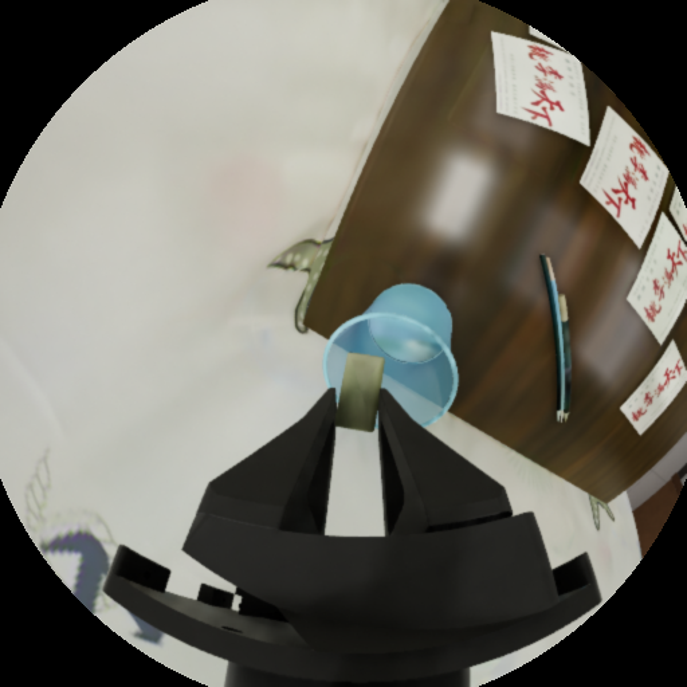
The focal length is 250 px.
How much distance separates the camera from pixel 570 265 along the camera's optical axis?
5.88 inches

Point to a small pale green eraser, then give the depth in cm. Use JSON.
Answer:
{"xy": [364, 388], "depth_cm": 11.5}

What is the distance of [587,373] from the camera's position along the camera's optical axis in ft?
0.57

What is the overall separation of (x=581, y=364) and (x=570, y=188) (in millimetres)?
166

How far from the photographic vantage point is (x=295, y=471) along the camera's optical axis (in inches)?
2.01

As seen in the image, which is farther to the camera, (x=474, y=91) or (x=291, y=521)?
(x=474, y=91)

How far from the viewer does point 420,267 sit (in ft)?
0.69

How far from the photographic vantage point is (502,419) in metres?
0.23

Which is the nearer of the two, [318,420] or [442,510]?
[442,510]

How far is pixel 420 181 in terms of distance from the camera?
17.6cm

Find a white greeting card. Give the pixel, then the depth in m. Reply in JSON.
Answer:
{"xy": [513, 110], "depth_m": 0.111}

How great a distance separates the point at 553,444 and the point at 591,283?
0.19m

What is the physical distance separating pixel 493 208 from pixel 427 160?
67mm

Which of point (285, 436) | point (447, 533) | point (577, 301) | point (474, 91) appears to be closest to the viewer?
point (447, 533)

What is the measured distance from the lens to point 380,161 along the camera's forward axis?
180 mm

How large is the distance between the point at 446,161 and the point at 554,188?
0.319 feet

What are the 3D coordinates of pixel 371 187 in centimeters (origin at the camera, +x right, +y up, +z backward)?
(2.4, 13.7, -19.3)

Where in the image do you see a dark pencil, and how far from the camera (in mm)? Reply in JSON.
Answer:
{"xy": [560, 299], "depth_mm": 160}

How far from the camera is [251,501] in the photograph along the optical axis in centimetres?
4.0

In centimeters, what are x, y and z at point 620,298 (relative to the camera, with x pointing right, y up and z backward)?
(26.0, 4.2, -13.3)
